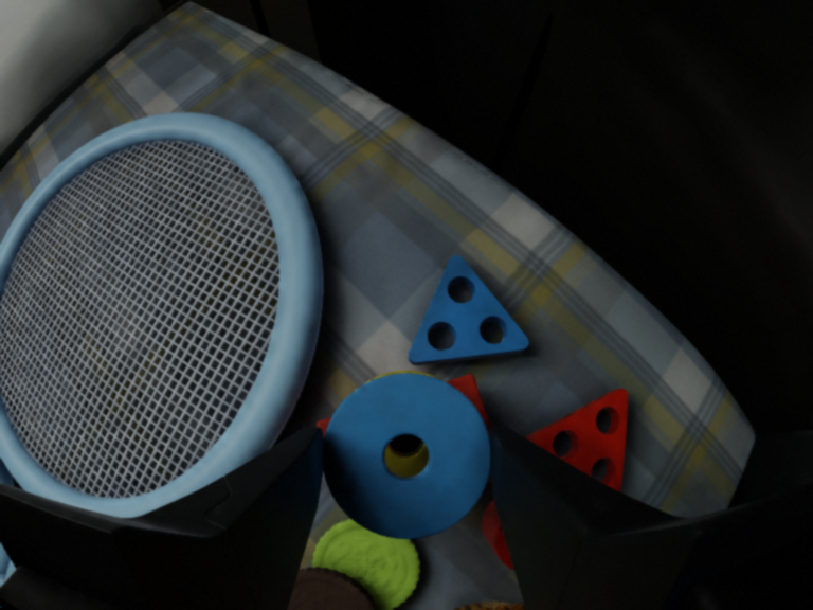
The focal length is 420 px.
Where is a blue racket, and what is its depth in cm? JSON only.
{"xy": [292, 364], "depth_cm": 16.0}
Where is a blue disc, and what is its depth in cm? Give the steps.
Position in the image: (396, 401)
Endpoints: (323, 455), (490, 455)
Size in the image = 490 - 323 = 167 px
Actual size ≈ 4.3 cm
Depth = focal length * actual size / size in the image = 420 * 4.3 / 167 = 10.8 cm
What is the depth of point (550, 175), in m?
0.716
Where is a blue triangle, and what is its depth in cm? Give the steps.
Position in the image: (446, 312)
Endpoints: (412, 364), (495, 297)
Size in the image = sqrt((495 - 412)^2 + (364 - 297)^2) = 107 px
Actual size ≈ 4.5 cm
Depth = focal length * actual size / size in the image = 420 * 4.5 / 107 = 17.7 cm
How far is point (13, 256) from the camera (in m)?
0.181
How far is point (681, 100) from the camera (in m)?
0.423
